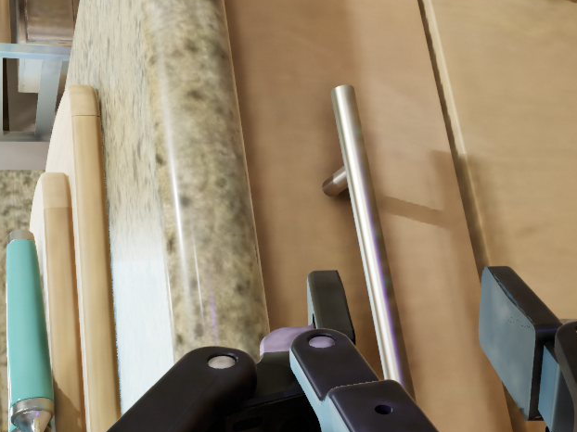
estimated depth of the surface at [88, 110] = 382 millimetres.
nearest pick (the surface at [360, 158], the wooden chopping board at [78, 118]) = The surface at [360, 158].
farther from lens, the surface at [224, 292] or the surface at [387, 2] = The surface at [387, 2].
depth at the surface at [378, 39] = 350 millimetres.
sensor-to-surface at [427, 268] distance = 319 millimetres.
